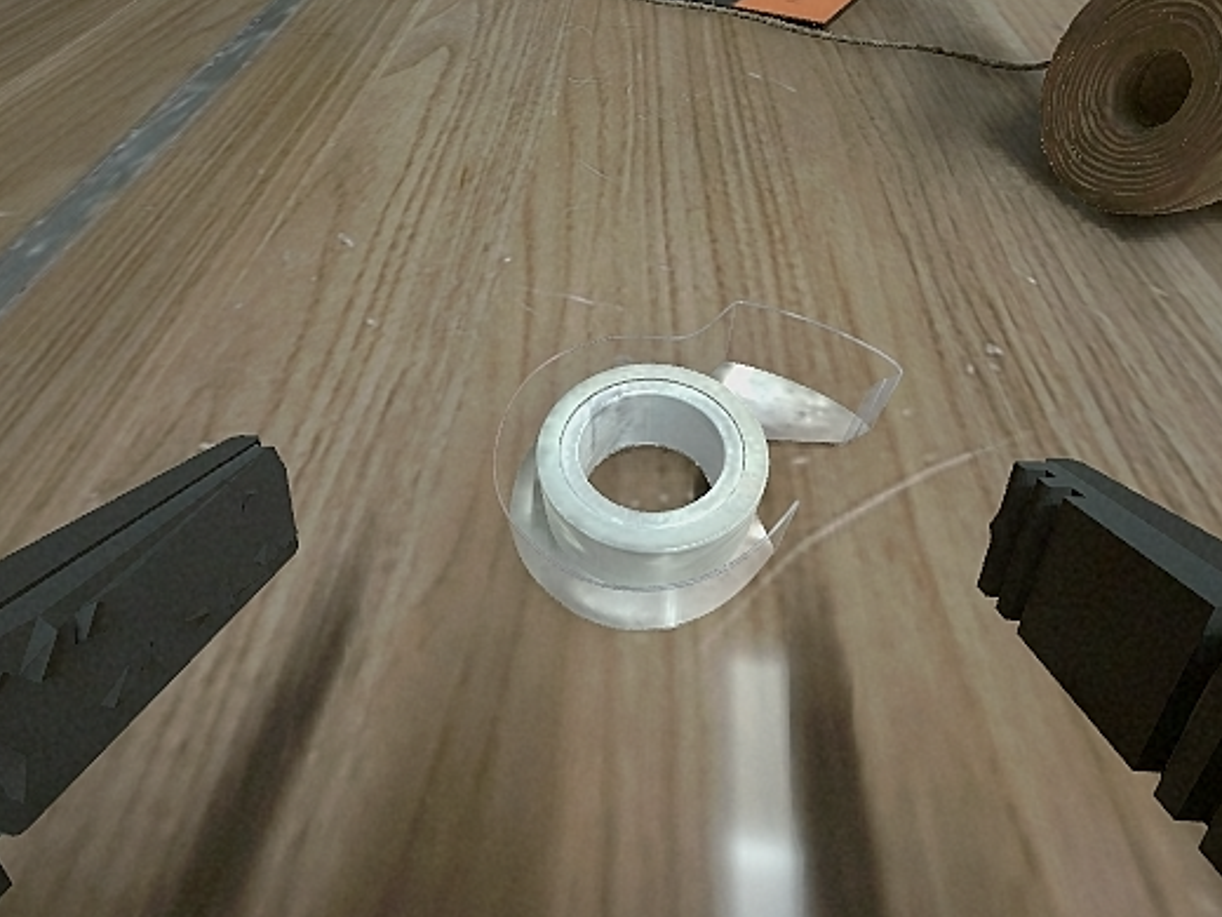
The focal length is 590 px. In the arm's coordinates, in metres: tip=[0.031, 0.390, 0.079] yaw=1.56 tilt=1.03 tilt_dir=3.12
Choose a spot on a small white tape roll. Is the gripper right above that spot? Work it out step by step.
Small white tape roll: at (685, 403)
Going straight down, the gripper lands at: (628, 647)
Offset right in the picture ≈ 0.011 m
Offset up in the picture ≈ 0.044 m
Picture right, in the arm's axes = (cos(yaw), sin(yaw)) = (cos(1.56), sin(1.56)) = (0.011, 1.000)
Picture up, in the arm's axes = (-sin(yaw), cos(yaw)) = (-1.000, 0.011)
Move = offset right * picture right + offset up * picture up = 0.011 * (0.011, 1.000) + 0.044 * (-1.000, 0.011) = (-0.044, 0.011) m
New position = tip + move = (0.031, 0.390) + (-0.044, 0.011) = (-0.013, 0.401) m
Length of the move = sqrt((-0.044)^2 + 0.011^2) = 0.045 m
Lined up (within 0.02 m)? 0.045 >= 0.02, so no
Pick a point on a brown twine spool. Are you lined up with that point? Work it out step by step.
Brown twine spool: at (1136, 118)
Going straight down, the gripper lands at: (628, 647)
Offset right in the picture ≈ 0.141 m
Offset up in the picture ≈ 0.150 m
Picture right, in the arm's axes = (cos(yaw), sin(yaw)) = (cos(1.56), sin(1.56)) = (0.011, 1.000)
Picture up, in the arm's axes = (-sin(yaw), cos(yaw)) = (-1.000, 0.011)
Move = offset right * picture right + offset up * picture up = 0.141 * (0.011, 1.000) + 0.150 * (-1.000, 0.011) = (-0.148, 0.143) m
New position = tip + move = (0.031, 0.390) + (-0.148, 0.143) = (-0.117, 0.533) m
Length of the move = sqrt((-0.148)^2 + 0.143^2) = 0.206 m
Lined up (within 0.02 m)? 0.206 >= 0.02, so no
